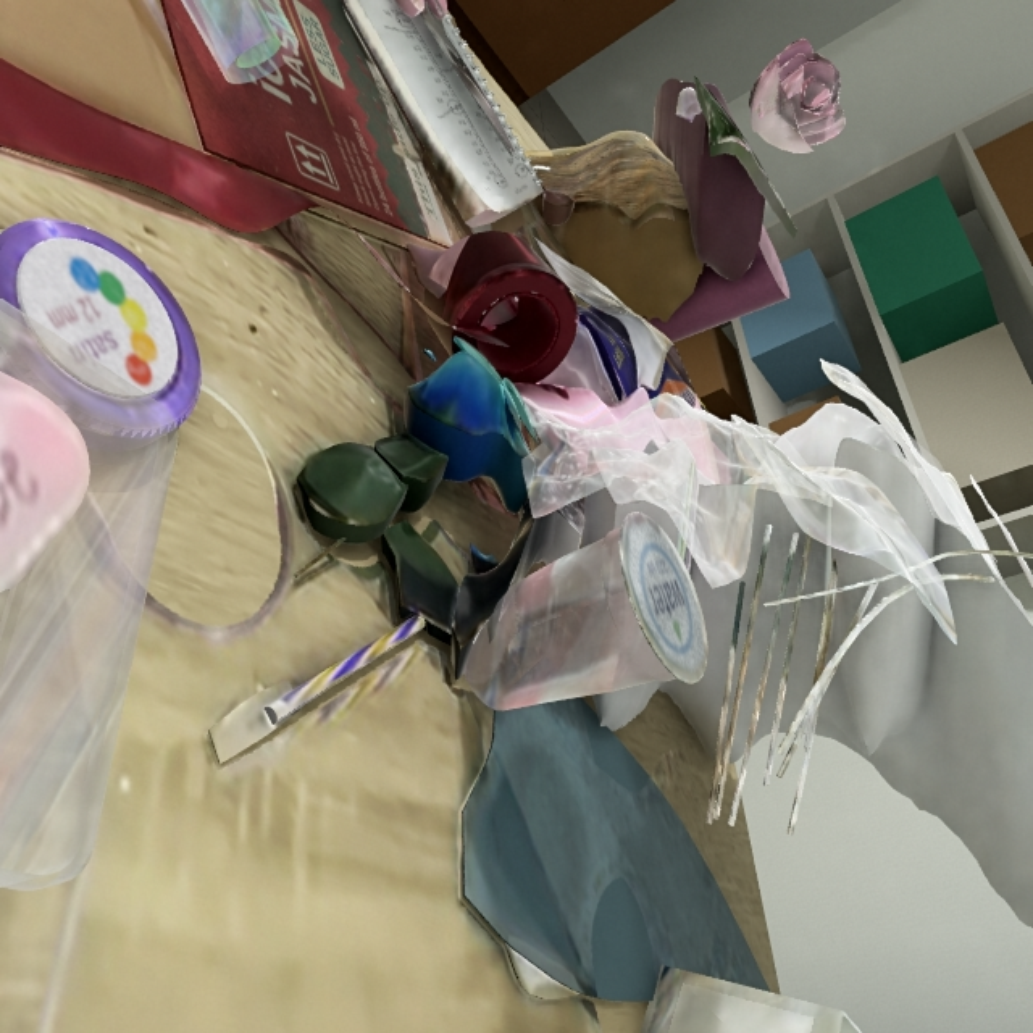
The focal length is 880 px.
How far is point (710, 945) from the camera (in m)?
0.469
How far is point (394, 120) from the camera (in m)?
0.488
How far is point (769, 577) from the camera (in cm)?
43.7
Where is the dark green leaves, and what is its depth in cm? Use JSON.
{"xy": [351, 485], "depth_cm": 33.1}
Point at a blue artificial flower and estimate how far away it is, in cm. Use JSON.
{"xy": [447, 420], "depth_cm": 37.4}
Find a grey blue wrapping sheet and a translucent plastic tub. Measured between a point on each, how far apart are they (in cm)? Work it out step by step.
Grey blue wrapping sheet: at (586, 817), depth ~ 40.7 cm
Translucent plastic tub: at (526, 649), depth ~ 34.4 cm
Gap in the image plane ~ 9.1 cm
Depth gap = 40.7 - 34.4 = 6.3 cm
Total distance = sqrt(gap in the image plane**2 + depth gap**2) = sqrt(9.1**2 + 6.3**2) = 11.1 cm
